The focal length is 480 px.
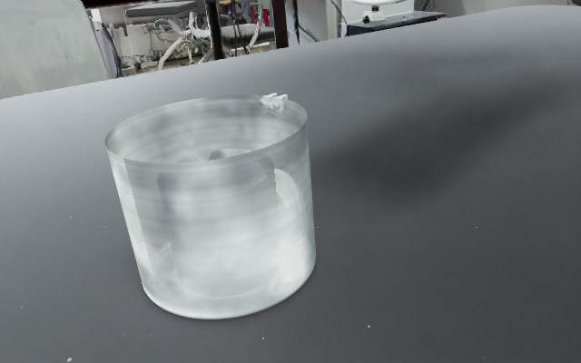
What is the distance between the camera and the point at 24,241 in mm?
189

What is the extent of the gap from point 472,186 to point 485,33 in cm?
38.2

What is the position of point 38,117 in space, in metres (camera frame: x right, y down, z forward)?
(-0.184, -0.047, 0.352)

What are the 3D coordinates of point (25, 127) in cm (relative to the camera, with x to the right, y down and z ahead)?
(-18.2, -3.7, 33.1)

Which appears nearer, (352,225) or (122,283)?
(122,283)

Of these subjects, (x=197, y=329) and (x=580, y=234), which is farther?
(x=580, y=234)

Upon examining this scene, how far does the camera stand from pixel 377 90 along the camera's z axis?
0.348m

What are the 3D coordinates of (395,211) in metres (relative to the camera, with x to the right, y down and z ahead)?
(0.041, 0.012, 0.187)

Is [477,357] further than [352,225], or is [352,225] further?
[352,225]

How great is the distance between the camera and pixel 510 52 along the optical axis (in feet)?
1.399

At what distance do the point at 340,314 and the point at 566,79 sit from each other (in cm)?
28.8

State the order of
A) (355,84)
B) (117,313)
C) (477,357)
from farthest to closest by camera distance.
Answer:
(355,84) → (117,313) → (477,357)

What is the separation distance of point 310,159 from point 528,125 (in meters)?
0.122

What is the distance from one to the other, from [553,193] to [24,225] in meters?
0.216

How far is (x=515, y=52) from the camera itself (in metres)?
0.425

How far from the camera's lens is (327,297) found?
0.474 feet

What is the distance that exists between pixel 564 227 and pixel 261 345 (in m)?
0.114

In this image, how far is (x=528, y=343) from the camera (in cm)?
12.2

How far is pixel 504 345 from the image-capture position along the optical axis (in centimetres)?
12.2

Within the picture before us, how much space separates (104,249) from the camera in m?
0.179

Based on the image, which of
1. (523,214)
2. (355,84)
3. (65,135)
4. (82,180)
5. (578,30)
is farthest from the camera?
(578,30)

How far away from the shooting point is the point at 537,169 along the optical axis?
0.212 metres

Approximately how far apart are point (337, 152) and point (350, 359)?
0.140m
